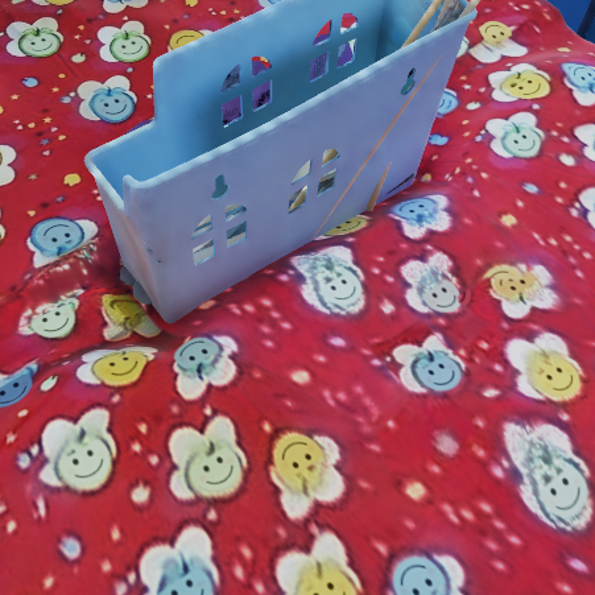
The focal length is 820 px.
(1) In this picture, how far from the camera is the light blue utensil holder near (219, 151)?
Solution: ~350 mm
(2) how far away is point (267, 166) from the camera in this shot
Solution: ~388 mm
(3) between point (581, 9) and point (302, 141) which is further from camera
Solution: Point (581, 9)
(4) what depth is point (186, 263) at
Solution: ~408 mm
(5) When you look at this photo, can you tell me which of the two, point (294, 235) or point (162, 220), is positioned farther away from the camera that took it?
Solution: Point (294, 235)
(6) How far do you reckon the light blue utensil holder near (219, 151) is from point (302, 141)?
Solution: ~57 mm
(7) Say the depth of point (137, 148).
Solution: ~409 mm
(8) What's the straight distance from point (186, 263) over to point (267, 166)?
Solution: ~64 mm
